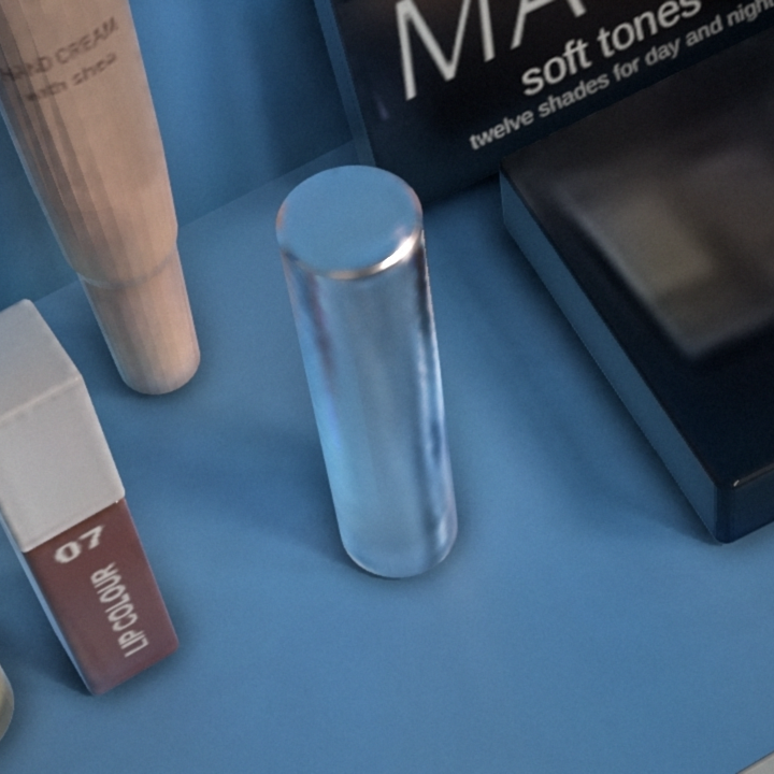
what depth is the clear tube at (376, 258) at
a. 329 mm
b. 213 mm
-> b. 213 mm
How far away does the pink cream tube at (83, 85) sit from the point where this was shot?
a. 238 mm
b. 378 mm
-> a. 238 mm
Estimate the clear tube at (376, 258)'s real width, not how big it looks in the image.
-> 17 mm
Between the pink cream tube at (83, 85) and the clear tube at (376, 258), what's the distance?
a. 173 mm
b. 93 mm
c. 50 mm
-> c. 50 mm
